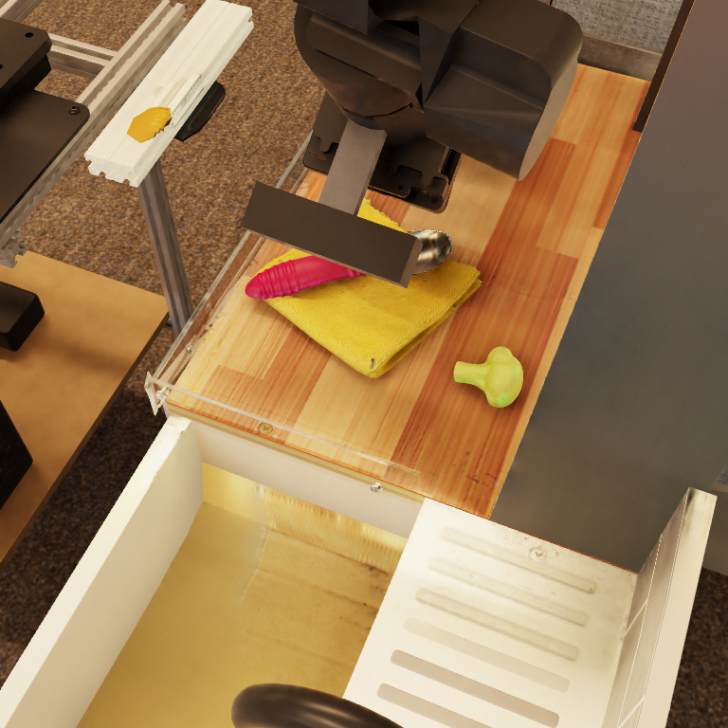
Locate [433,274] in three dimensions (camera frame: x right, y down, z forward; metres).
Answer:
(0.044, -0.056, 0.614)

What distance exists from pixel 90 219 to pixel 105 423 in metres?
0.340

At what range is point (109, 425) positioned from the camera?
1169 mm

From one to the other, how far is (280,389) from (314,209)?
0.388 feet

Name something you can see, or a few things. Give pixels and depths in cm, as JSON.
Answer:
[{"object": "green toy broccoli", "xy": [500, 388], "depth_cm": 54.7}]

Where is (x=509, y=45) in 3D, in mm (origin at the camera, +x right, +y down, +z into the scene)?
(59, -128, 393)

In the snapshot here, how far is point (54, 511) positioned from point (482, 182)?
2.223ft

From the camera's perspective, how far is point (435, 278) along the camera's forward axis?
2.007 ft

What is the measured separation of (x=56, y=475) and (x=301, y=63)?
87.5 cm

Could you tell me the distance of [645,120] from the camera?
0.689 m

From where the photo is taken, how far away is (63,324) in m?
1.042

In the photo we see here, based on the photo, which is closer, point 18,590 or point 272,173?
point 18,590

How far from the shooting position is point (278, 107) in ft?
4.909

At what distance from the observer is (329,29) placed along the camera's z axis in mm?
426

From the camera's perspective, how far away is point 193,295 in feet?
4.212

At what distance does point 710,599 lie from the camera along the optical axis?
1.046m

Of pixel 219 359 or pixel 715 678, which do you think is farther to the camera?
pixel 715 678

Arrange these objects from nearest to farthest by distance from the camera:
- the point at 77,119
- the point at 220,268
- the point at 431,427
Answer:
the point at 431,427, the point at 77,119, the point at 220,268
